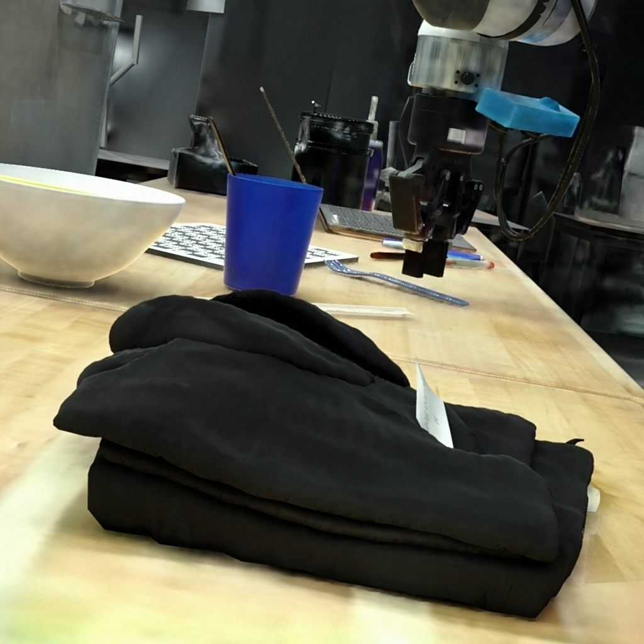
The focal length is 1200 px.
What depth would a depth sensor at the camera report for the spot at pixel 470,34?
1113 mm

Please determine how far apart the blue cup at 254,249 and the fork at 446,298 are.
251 mm

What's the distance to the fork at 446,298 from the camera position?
1170 mm

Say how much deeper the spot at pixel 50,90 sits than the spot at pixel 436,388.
1189 mm

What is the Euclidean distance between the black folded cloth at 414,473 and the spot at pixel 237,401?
71 mm

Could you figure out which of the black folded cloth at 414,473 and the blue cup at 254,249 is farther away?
the blue cup

